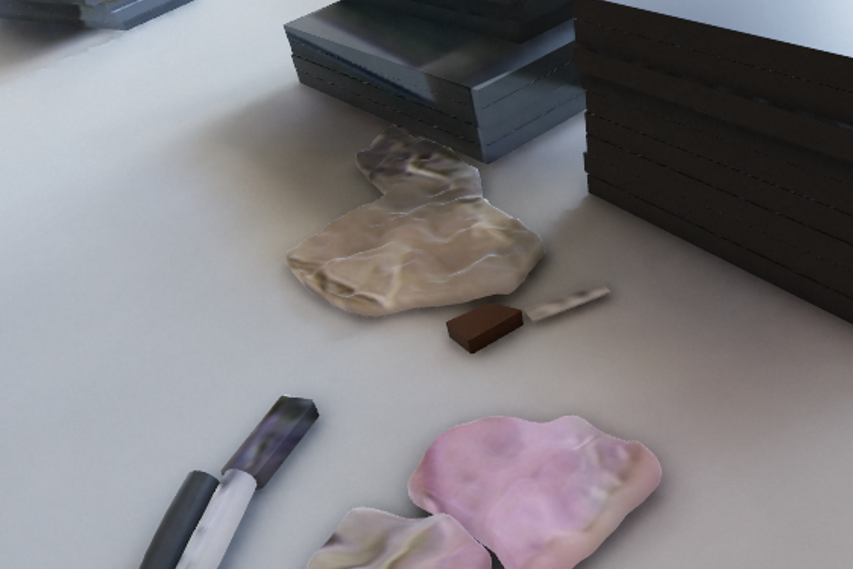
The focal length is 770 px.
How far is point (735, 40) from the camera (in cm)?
43.1
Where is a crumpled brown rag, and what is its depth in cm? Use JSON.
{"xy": [409, 261], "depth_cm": 57.6}
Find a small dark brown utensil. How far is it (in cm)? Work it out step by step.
Position in the image: (491, 330)
Endpoints: (454, 340), (522, 309)
Apparent size = sqrt((522 - 454)^2 + (340 - 309)^2) = 75 px
Actual size: about 4.9 cm
Depth = focal length * actual size / apparent size = 770 * 4.9 / 75 = 50.3 cm
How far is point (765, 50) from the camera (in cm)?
41.7
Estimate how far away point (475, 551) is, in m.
0.373
